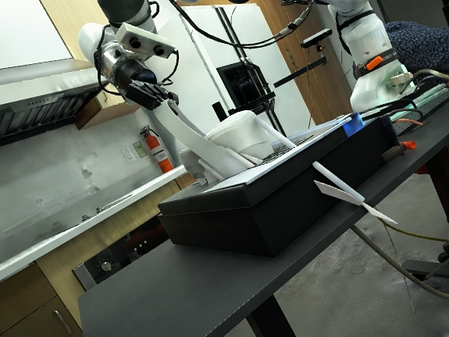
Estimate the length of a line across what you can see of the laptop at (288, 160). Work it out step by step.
Real span ≈ 37.1 cm
Opposite edges: (184, 214), (362, 123)
Span in pixels = √((362 - 184)² + (214 - 123)²) = 200 px
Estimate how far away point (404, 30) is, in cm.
129.8
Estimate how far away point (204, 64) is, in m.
2.032
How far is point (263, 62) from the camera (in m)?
2.395
